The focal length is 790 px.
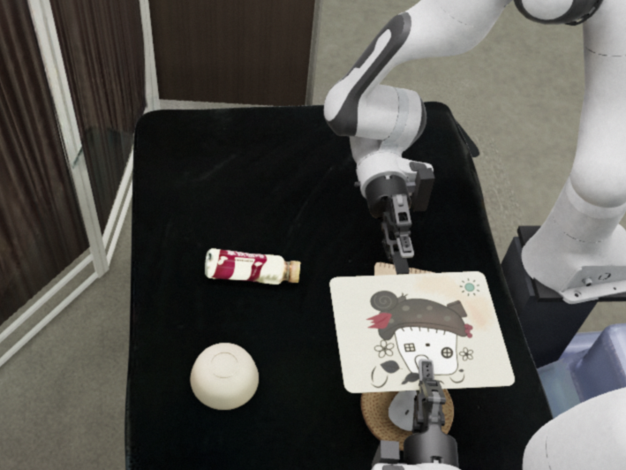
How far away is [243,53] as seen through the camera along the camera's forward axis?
7.900 ft

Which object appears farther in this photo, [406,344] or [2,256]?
[2,256]

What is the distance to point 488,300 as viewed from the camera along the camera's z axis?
1295 millimetres

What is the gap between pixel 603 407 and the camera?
0.73 m

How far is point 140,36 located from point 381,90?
1.16 m

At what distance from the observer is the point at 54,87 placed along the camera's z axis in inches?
67.73

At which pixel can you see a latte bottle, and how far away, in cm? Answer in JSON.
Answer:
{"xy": [219, 268], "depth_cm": 144.6}

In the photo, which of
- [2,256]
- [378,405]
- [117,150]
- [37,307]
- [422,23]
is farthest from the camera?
[117,150]

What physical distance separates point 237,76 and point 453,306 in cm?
142.6

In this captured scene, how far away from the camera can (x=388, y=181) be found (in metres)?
1.39

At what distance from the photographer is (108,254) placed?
2.35 m

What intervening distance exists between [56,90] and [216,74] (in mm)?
810

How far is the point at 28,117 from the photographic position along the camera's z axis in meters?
1.71

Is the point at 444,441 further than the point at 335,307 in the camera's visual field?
No

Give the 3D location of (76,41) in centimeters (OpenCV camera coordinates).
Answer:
(-54.5, -44.5, 178.2)

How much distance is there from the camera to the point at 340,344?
1.22 meters

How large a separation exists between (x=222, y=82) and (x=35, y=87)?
89.2cm

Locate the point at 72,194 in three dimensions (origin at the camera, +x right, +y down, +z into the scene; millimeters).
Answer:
(-620, -104, 2003)
